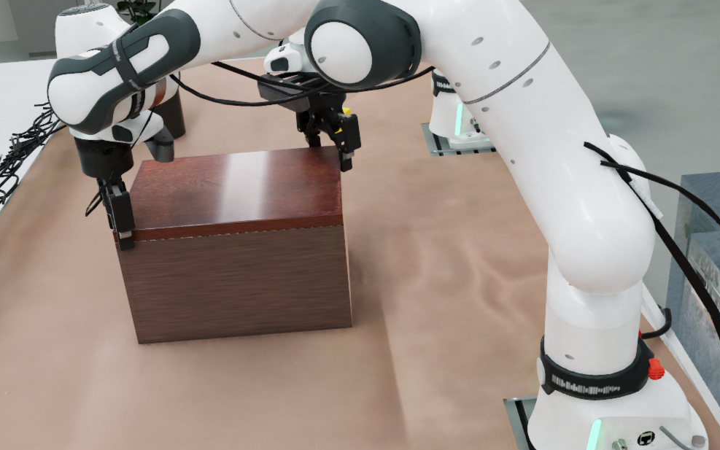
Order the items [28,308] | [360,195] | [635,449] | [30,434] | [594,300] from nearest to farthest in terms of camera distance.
[594,300], [635,449], [30,434], [28,308], [360,195]

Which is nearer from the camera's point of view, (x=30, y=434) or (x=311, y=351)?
(x=30, y=434)

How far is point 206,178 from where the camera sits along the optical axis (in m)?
1.453

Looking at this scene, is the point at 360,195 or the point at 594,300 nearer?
the point at 594,300

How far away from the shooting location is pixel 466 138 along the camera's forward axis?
78.02 inches

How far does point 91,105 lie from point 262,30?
24.7 cm

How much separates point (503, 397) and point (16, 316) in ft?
2.768

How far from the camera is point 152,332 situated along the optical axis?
140.2 cm

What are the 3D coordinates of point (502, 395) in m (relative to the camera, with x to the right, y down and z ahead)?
(0.202, 0.242, 1.245)

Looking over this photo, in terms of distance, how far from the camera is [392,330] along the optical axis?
1.401 metres

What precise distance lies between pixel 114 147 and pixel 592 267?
0.705m

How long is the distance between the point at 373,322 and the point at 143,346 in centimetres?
37.1

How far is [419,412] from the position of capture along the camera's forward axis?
4.021ft

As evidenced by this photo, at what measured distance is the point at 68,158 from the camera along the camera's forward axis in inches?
82.60

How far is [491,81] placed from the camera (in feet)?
2.900

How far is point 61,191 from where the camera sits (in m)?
1.939

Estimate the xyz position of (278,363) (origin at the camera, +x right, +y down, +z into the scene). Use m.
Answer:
(-0.125, 0.213, 1.345)

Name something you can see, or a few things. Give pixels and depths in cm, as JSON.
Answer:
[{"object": "brown wooden drawer cabinet", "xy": [225, 257], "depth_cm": 134.0}]
